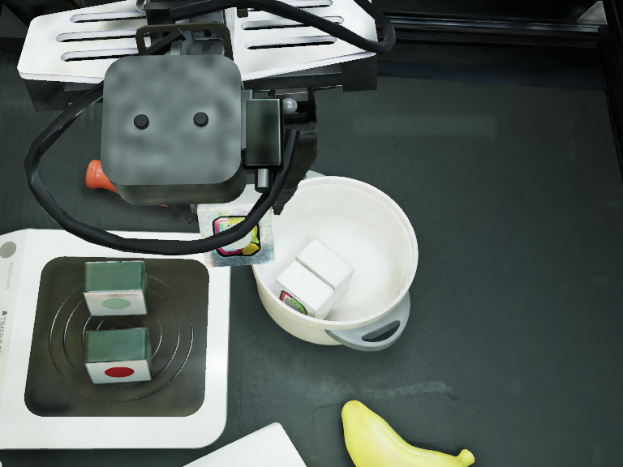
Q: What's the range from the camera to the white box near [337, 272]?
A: 641 millimeters
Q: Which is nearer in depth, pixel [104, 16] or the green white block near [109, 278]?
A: pixel [104, 16]
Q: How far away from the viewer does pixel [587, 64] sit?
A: 807 millimeters
